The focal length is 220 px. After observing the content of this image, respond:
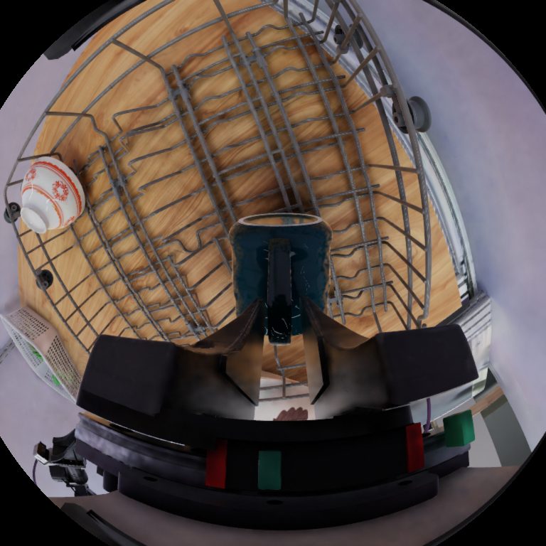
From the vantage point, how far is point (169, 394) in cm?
2.8

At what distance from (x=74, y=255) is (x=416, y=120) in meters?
0.475

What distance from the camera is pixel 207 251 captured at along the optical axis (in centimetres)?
25.4

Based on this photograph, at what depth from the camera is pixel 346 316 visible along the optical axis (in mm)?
290

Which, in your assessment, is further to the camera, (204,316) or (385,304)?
(204,316)

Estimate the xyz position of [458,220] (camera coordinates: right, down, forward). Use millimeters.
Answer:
(289, -82, 250)

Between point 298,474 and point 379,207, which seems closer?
point 298,474

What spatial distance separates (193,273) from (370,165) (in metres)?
0.243

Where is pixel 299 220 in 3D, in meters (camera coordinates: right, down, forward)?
(0.023, -0.046, 0.186)

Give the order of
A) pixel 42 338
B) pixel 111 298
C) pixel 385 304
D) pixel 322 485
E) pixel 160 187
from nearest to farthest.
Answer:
1. pixel 322 485
2. pixel 160 187
3. pixel 385 304
4. pixel 111 298
5. pixel 42 338

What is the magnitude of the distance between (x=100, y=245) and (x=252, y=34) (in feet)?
1.090

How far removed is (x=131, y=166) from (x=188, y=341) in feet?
0.906

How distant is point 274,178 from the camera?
0.210 metres

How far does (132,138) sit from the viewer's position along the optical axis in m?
0.187

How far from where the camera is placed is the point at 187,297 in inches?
11.40

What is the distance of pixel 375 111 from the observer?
16.6cm

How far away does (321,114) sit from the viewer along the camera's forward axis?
174mm
